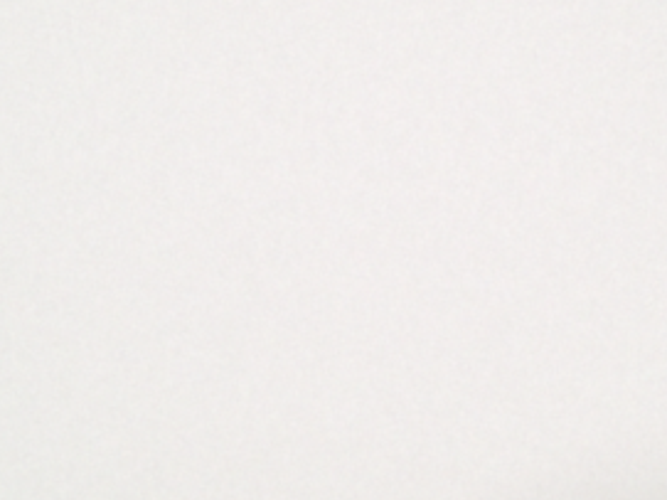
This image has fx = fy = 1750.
I'd like the distance from the camera to the point at (77, 50). [millimeters] Just the number. -> 113
Distance between the point at (198, 294) and the point at (77, 50) please
[millimeters] Just the number. -> 17
What's the camera depth reading for the point at (338, 289)? [millimeters] Just the number. -> 111
What's the depth to the point at (198, 294)? [millimeters] Just the number. -> 111
How far is the point at (552, 392) from where the picture was taken? [millimeters] Just the number. -> 111
Estimate depth: the point at (500, 422). [millimeters] Just the number. -> 111
